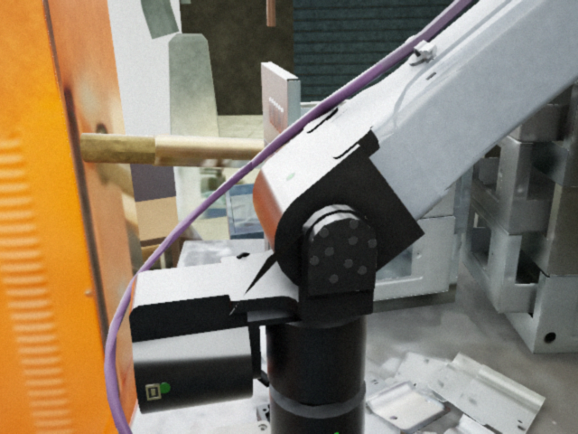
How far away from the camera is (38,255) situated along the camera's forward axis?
3.098ft

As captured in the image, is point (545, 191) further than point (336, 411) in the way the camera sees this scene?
Yes

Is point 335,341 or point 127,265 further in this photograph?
point 127,265

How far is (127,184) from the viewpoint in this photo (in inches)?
52.89

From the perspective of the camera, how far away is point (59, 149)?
0.882 m

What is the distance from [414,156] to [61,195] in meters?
0.782

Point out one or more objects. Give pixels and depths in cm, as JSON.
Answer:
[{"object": "bent metal plate", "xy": [498, 400], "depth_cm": 51.7}, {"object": "silver component", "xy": [400, 406], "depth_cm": 50.2}]

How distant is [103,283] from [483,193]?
72.2 centimetres

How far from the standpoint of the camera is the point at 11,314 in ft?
3.213

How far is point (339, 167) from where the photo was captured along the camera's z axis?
0.812 feet

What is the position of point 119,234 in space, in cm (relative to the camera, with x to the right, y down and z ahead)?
(-37.1, 3.9, 121.9)

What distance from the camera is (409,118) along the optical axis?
25.3cm

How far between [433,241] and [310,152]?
0.380 meters

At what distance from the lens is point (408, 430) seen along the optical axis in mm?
469

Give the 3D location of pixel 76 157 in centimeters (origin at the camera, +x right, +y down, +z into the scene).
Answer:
(-35.4, -9.9, 92.6)

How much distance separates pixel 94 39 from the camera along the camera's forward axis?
1.101m

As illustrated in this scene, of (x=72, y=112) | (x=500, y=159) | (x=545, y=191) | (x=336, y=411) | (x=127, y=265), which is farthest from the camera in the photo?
(x=127, y=265)

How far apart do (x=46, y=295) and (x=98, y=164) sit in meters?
0.266
